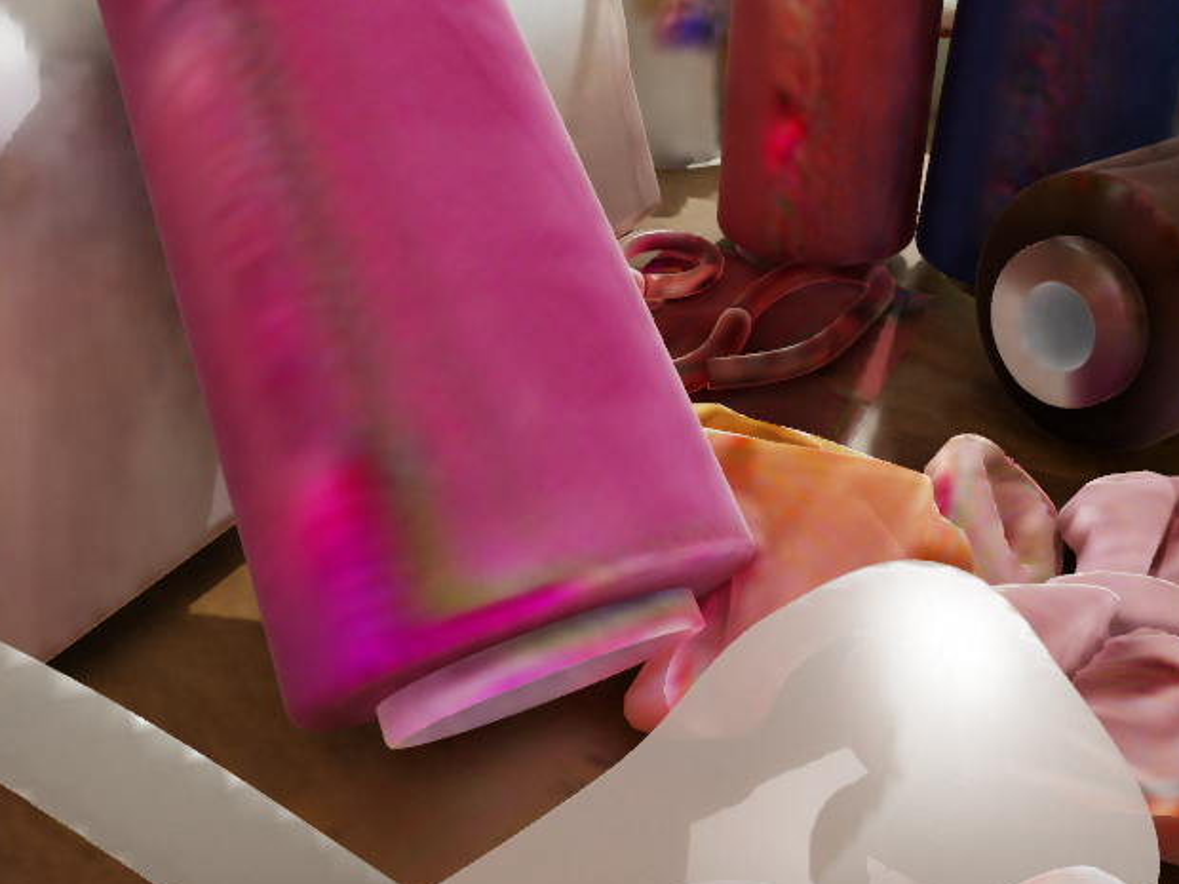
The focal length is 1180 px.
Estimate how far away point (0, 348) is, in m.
0.145
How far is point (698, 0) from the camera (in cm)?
32.1
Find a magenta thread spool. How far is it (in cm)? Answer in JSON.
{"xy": [312, 33], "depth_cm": 12.7}
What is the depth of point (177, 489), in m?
0.169
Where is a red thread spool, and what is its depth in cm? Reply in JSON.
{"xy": [818, 183], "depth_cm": 25.7}
